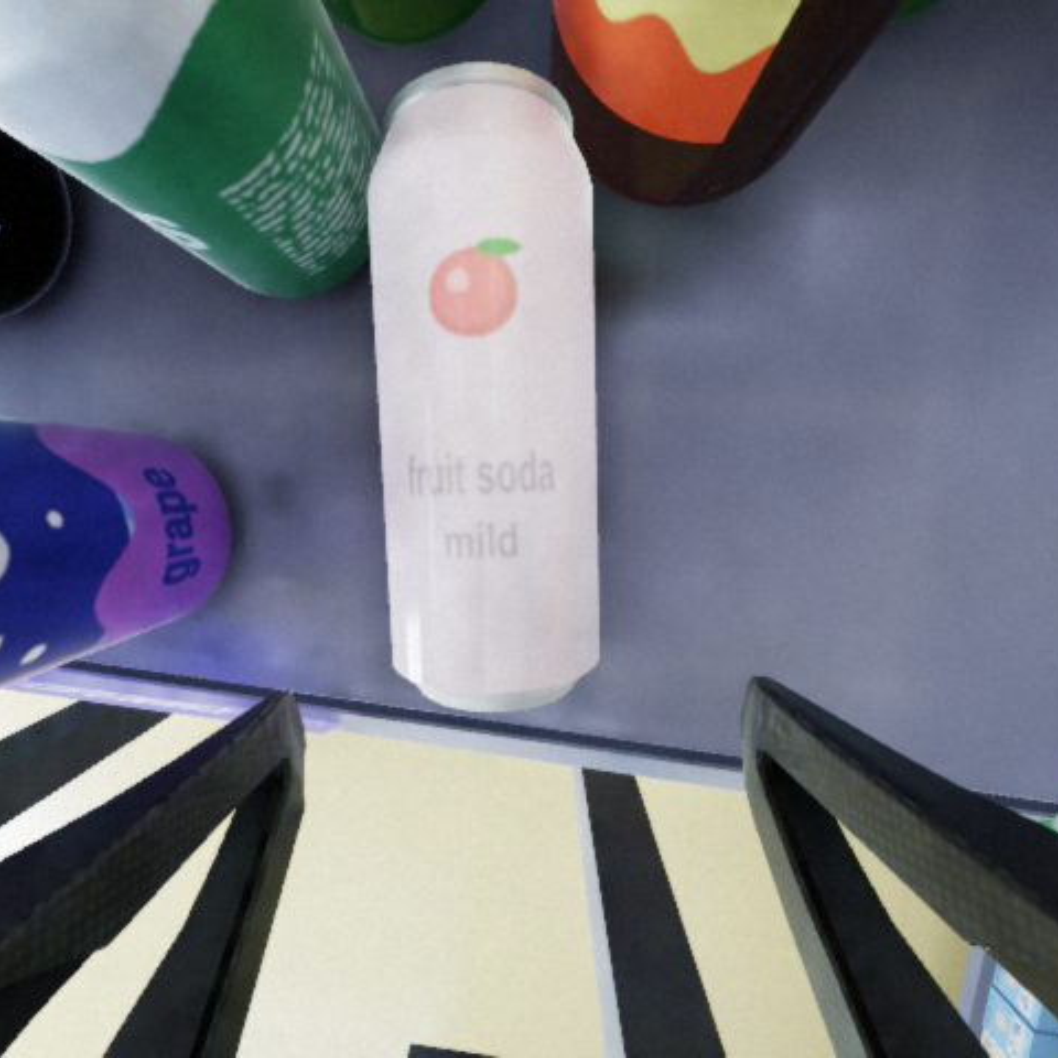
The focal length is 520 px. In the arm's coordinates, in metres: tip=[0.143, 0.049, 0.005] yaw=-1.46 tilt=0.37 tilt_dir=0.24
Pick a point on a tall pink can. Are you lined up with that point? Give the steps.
Tall pink can: at (472, 340)
Spot straight below the gripper: (517, 671)
Gap right in the picture ≈ -0.006 m
Gap up in the picture ≈ 0.074 m
Picture right, in the arm's axes = (cos(yaw), sin(yaw)) = (cos(-1.46), sin(-1.46)) = (0.111, -0.994)
Picture up, in the arm's axes = (-sin(yaw), cos(yaw)) = (0.994, 0.111)
Move = gap right · picture right + gap up · picture up = -0.006 · (0.111, -0.994) + 0.074 · (0.994, 0.111) = (0.073, 0.014) m
New position = tip + move = (0.143, 0.049) + (0.073, 0.014) = (0.216, 0.063) m
Distance to move = √(0.073² + 0.014²) = 0.074 m
Lined up (within 0.02 m)? 0.074 ≥ 0.02, so no
